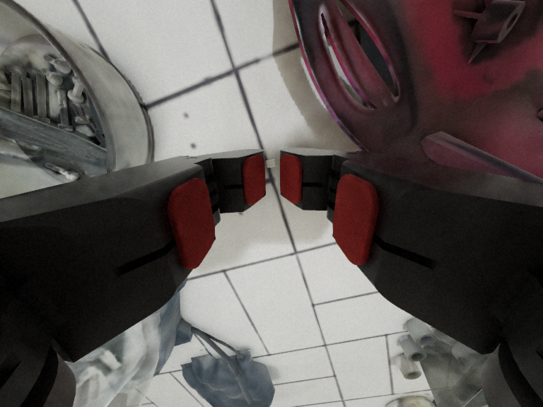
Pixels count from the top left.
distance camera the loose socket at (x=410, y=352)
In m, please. 0.264m
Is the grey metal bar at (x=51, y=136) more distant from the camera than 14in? No
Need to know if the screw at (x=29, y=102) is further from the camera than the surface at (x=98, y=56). Yes
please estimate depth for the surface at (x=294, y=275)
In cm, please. 23.8cm
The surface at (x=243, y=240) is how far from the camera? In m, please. 0.216m
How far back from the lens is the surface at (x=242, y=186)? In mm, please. 123mm
